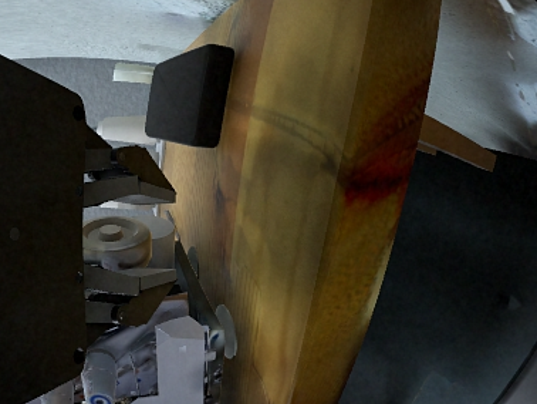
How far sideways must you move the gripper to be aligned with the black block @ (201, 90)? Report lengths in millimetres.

right 8 millimeters

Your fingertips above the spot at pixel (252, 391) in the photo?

yes

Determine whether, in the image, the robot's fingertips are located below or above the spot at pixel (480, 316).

above

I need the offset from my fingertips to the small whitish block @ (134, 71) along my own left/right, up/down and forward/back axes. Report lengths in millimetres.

left 172 millimeters, up 243 millimeters, forward 177 millimeters

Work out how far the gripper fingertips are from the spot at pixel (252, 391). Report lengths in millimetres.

approximately 118 millimeters

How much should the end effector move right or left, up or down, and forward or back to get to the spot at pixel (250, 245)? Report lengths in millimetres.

right 52 millimeters, down 5 millimeters, forward 18 millimeters

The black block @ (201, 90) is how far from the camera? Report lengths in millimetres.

approximately 190 millimeters

